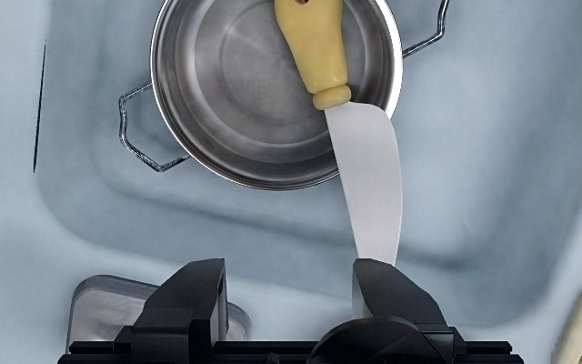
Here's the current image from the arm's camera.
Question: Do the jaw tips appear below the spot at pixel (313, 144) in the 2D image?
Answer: Yep.

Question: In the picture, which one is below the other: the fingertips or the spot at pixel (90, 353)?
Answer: The spot at pixel (90, 353).

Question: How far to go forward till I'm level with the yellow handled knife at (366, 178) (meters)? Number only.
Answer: 0.071

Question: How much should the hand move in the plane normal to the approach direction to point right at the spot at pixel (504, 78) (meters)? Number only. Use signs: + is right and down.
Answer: (0.094, -0.064)

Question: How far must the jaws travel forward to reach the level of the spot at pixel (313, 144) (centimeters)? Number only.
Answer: 10.6

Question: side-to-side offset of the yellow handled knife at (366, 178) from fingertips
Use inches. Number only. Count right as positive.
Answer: 1.2

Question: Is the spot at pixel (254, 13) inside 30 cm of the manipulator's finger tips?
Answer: Yep.

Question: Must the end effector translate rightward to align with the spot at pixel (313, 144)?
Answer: Yep.

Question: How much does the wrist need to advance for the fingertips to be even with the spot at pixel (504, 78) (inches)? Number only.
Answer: 3.9

